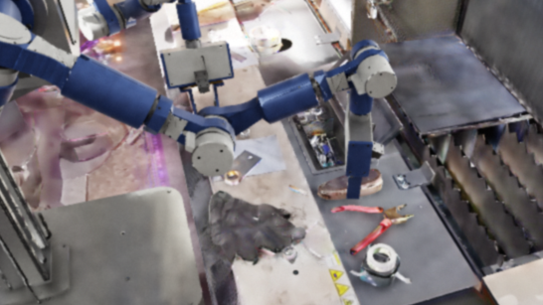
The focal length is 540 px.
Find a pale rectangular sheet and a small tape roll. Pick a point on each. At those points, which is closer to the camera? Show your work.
Pale rectangular sheet: pixel (271, 163), depth ≈ 126.4 cm
Small tape roll: pixel (392, 256), depth ≈ 104.9 cm
Comparison: 104.9 < 126.4
Closer to the camera: small tape roll
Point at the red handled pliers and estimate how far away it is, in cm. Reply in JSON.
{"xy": [392, 220], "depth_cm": 117.0}
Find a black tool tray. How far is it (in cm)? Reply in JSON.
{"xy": [329, 128], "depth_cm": 152.5}
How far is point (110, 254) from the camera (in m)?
1.608
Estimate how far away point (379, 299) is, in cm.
104.7
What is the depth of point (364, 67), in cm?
86.2
